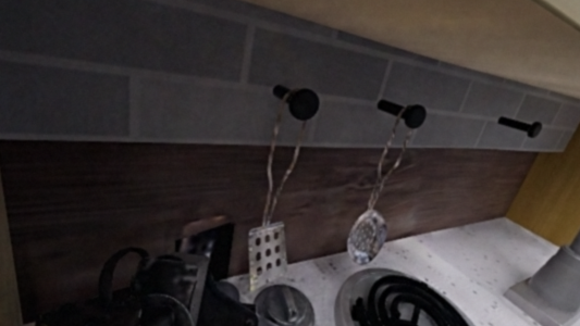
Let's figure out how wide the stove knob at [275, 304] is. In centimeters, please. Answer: 3.6 cm
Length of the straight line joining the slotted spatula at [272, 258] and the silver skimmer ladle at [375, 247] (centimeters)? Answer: 10.3 cm
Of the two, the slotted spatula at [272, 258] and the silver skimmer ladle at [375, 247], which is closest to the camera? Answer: The slotted spatula
